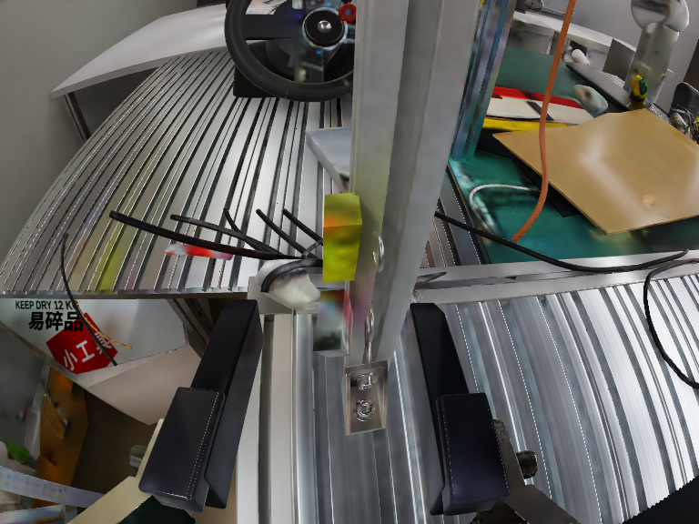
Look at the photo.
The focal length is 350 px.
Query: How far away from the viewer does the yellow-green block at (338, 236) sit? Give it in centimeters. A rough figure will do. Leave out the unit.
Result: 11
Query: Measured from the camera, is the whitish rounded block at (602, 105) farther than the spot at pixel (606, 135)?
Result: Yes
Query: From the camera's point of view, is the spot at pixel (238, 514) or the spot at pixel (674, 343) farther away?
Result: spot at pixel (674, 343)
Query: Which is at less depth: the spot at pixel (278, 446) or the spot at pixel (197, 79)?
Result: spot at pixel (278, 446)
